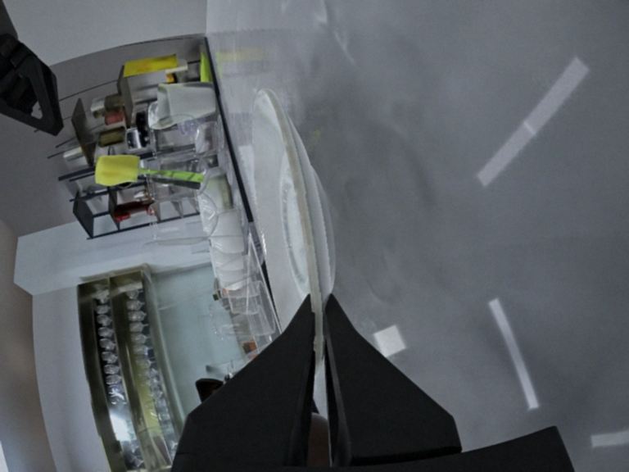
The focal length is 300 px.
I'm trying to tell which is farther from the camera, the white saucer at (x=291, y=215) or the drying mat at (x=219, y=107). The drying mat.
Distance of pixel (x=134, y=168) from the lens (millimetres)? 421 mm.
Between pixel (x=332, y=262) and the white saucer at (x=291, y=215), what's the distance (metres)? 0.051 m.
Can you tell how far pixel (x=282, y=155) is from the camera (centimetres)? 17.0 cm.
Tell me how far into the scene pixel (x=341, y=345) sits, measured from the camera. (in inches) 2.8 in.
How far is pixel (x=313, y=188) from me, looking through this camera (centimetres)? 10.2 cm.
